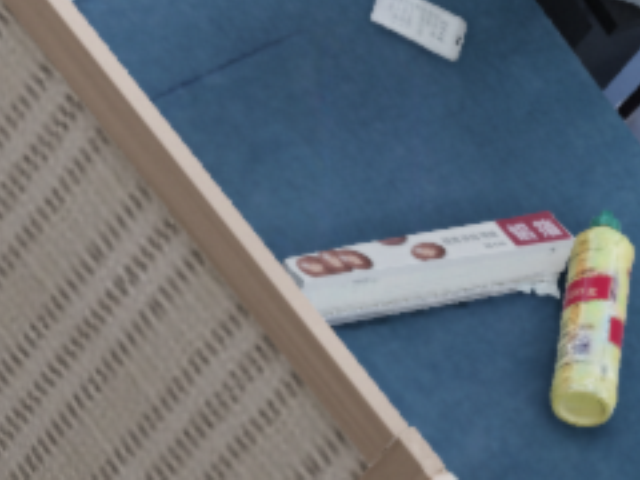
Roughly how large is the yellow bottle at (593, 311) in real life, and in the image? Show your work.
Real size ≈ 20.1 cm
Endpoints: (579, 426), (604, 227)
Apparent size = √((604 - 579)² + (426 - 227)²) = 201 px
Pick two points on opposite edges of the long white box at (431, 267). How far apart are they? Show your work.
Real size ≈ 7.0 cm
Endpoints: (425, 232), (438, 306)
Apparent size = √((438 - 425)² + (306 - 232)²) = 75 px
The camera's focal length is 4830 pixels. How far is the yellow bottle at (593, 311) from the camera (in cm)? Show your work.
Depth = focal length · real size / apparent size = 4830 · 20.1 / 201 = 483.0 cm
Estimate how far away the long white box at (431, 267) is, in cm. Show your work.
Depth = focal length · real size / apparent size = 4830 · 7.0 / 75 = 450.8 cm
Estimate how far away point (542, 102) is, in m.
4.76
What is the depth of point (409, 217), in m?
4.58
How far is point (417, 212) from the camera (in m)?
4.59
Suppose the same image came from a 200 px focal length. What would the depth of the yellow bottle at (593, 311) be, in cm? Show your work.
Depth = focal length · real size / apparent size = 200 · 20.1 / 201 = 20.0 cm
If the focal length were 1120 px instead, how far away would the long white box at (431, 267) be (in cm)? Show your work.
Depth = focal length · real size / apparent size = 1120 · 7.0 / 75 = 104.5 cm
